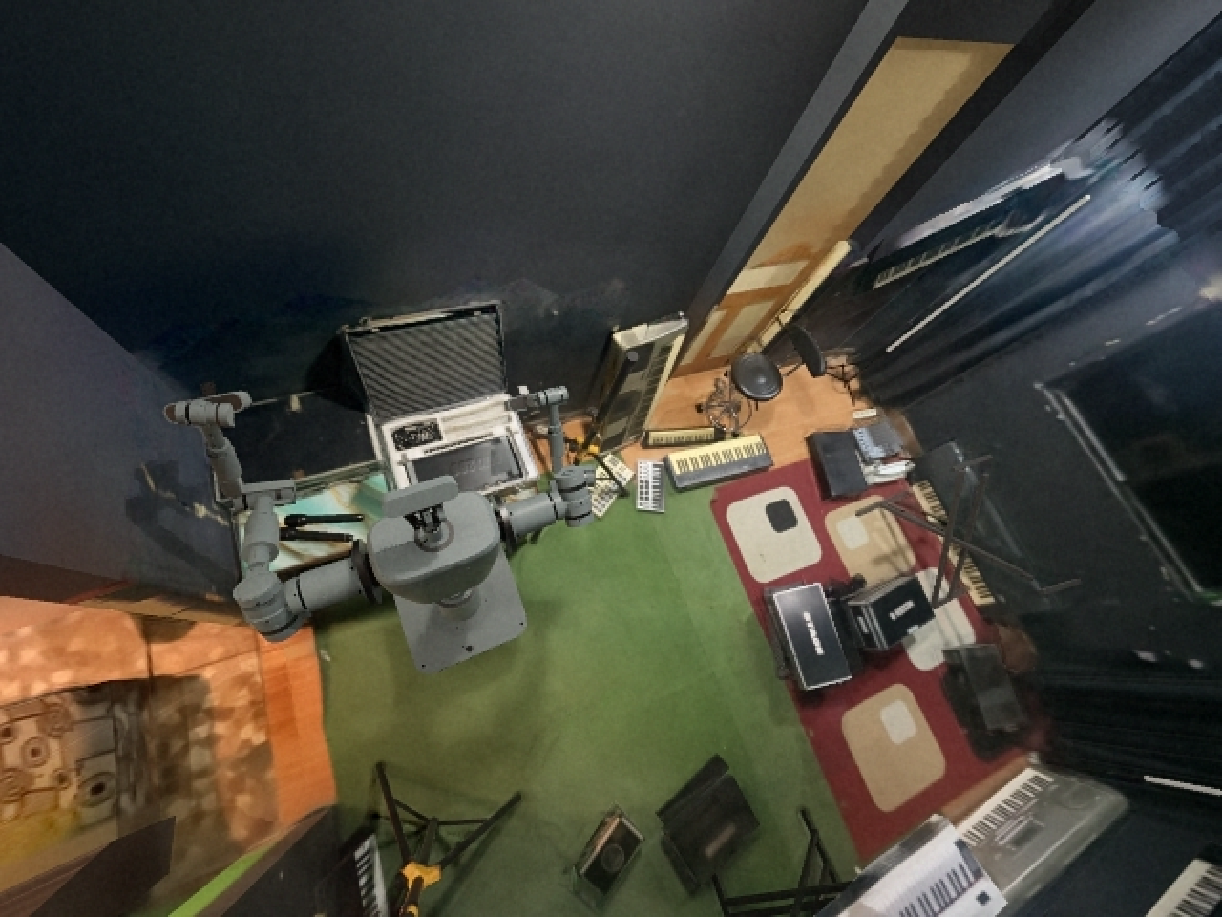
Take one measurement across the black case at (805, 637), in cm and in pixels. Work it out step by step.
Physical size ≈ 28.7 cm
Edge pixels: (785, 644), (833, 628)
Size in the image = √((833 - 785)² + (644 - 628)²) = 51 px
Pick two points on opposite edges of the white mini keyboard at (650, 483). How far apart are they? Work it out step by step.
Physical size ≈ 31.4 cm
Edge pixels: (650, 462), (650, 511)
Size in the image = 511 - 462 = 49 px
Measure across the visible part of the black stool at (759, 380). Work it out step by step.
Physical size ≈ 33.0 cm
Edge pixels: (741, 353), (773, 399)
Size in the image = √((773 - 741)² + (399 - 353)²) = 56 px
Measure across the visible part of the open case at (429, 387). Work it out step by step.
Physical size ≈ 52.6 cm
Edge pixels: (372, 408), (503, 362)
Size in the image = √((503 - 372)² + (408 - 362)²) = 139 px
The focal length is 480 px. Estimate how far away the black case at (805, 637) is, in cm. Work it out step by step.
Depth = focal length · physical size / size in the image = 480 · 28.7 / 51 = 270.1 cm
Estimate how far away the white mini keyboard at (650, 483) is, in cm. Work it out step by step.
Depth = focal length · physical size / size in the image = 480 · 31.4 / 49 = 307.6 cm
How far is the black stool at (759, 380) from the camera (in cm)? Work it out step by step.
Depth = focal length · physical size / size in the image = 480 · 33.0 / 56 = 282.9 cm
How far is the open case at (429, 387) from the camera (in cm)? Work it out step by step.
Depth = focal length · physical size / size in the image = 480 · 52.6 / 139 = 181.6 cm
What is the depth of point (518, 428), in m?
2.005
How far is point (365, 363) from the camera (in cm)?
168.5
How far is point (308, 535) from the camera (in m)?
1.700
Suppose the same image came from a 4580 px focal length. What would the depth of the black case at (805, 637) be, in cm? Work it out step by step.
Depth = focal length · physical size / size in the image = 4580 · 28.7 / 51 = 2577.4 cm
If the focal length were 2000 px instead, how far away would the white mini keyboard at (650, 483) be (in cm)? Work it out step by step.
Depth = focal length · physical size / size in the image = 2000 · 31.4 / 49 = 1281.6 cm
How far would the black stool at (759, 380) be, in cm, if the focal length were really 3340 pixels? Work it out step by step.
Depth = focal length · physical size / size in the image = 3340 · 33.0 / 56 = 1968.2 cm
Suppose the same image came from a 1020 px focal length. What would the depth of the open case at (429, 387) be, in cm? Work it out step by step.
Depth = focal length · physical size / size in the image = 1020 · 52.6 / 139 = 386.0 cm
